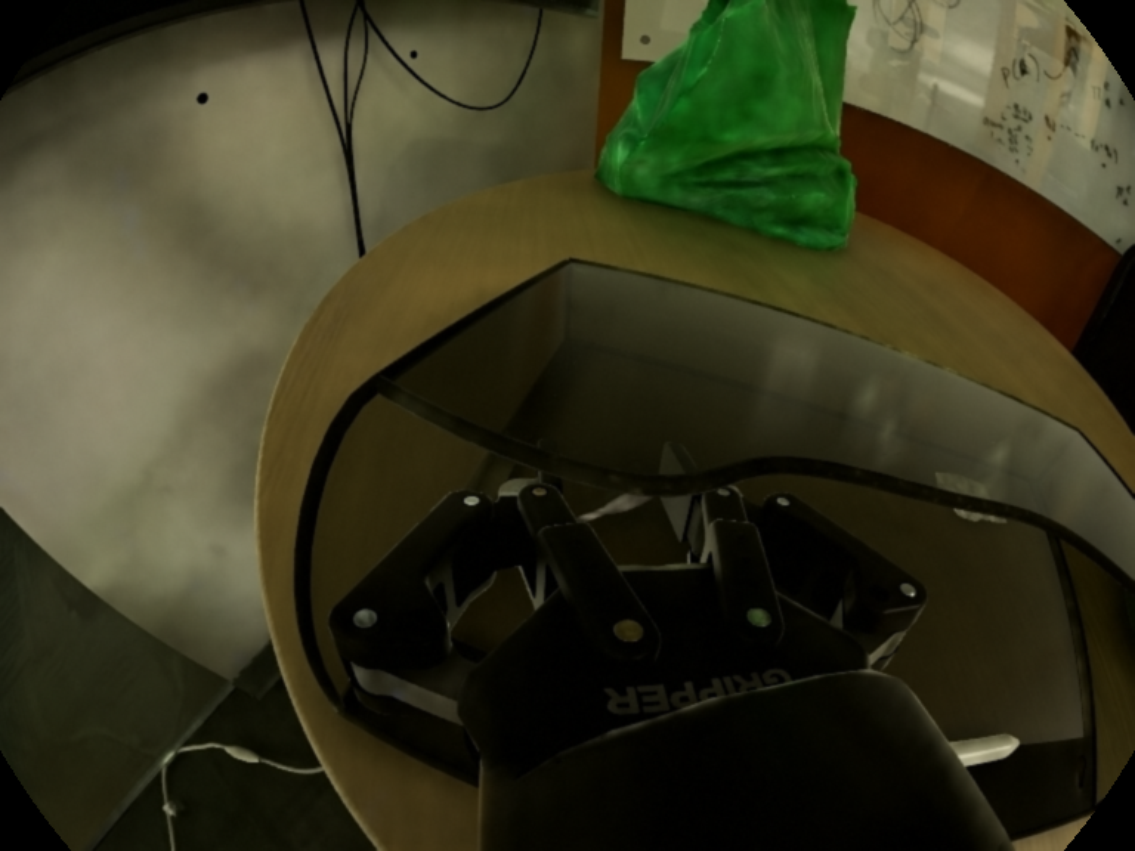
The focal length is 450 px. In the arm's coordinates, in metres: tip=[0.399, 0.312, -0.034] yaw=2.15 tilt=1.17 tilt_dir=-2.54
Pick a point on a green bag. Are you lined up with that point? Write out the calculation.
Green bag: pixel (714, 139)
Going straight down, the gripper lands at: (605, 477)
Error right in the picture ≈ 0.112 m
Error up in the picture ≈ 0.270 m
Picture right, in the arm's axes = (cos(yaw), sin(yaw)) = (cos(2.15), sin(2.15)) = (-0.547, 0.837)
Picture up, in the arm's axes = (-sin(yaw), cos(yaw)) = (-0.837, -0.547)
Move = error right × picture right + error up × picture up = 0.112 × (-0.547, 0.837) + 0.270 × (-0.837, -0.547) = (-0.287, -0.054) m
Goal = tip + move = (0.399, 0.312) + (-0.287, -0.054) = (0.112, 0.258) m
Length of the move = √((-0.287)² + (-0.054)²) = 0.292 m
Lined up (within 0.02 m)? 0.292 ≥ 0.02, so no
